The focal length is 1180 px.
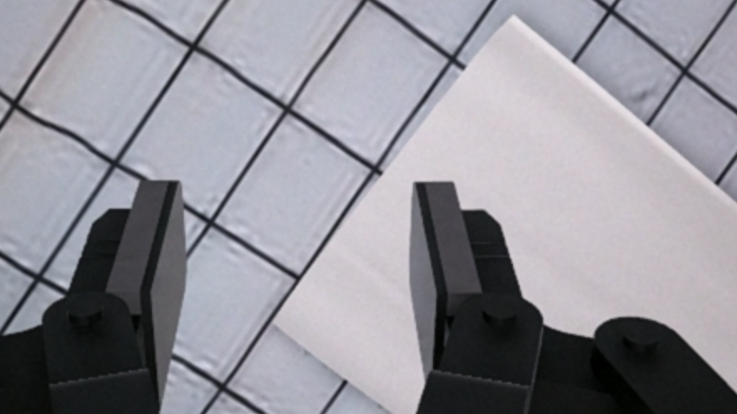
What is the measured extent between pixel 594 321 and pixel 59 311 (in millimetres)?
314

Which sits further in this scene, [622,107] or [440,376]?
[622,107]

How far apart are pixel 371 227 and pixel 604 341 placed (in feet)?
0.855

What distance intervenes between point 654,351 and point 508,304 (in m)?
0.020

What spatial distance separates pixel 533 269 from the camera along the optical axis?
43.7 centimetres

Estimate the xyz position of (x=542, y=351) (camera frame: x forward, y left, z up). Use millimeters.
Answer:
(166, -24, -20)

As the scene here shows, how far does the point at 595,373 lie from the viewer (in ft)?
0.525

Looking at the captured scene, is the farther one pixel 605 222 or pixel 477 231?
pixel 605 222

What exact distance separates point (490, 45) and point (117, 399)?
29.4cm

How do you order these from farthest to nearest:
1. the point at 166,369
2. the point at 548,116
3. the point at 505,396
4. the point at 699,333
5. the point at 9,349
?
the point at 699,333 > the point at 548,116 > the point at 166,369 > the point at 9,349 > the point at 505,396

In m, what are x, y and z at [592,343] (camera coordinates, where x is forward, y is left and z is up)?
(0.168, -0.031, -0.019)

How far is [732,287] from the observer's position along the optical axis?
460mm

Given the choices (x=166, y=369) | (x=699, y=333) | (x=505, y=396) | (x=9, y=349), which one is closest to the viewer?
(x=505, y=396)

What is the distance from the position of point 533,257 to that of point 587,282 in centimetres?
2.4

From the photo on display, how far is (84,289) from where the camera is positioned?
176 millimetres

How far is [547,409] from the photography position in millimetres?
162

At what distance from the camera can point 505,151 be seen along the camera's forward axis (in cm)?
42.3

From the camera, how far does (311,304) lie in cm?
41.8

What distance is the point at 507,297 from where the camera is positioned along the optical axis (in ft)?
0.552

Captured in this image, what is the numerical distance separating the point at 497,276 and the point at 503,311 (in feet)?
0.065

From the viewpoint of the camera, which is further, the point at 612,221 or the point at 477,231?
the point at 612,221

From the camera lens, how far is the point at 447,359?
0.155 metres

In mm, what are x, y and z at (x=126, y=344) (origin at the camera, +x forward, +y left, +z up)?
(156, 32, -18)
